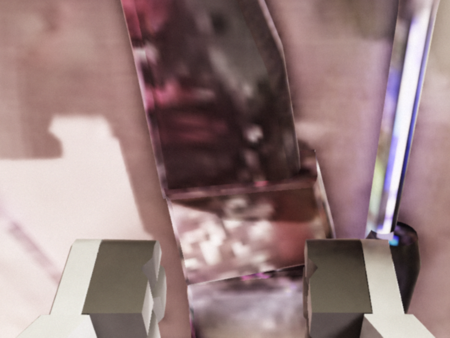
**Compute the lateral displacement of the screwdriver @ (402,249) from the center of the fingertips.**
Right: 3.6 cm

**Relative to the gripper, how far over to the left or right is the point at (193,216)?**
Left: 0.9 cm

**How far laterally do the gripper fingers have to travel to be aligned with the point at (440,42)?**
Right: 3.9 cm

**Give the along-axis distance from the fingertip plane to the point at (440,42).**
2.7 cm

**How far to go forward till I'm level with the screwdriver @ (402,249)?**
1.1 cm

**From the camera, how far is the point at (193,216)?**
12.1 cm

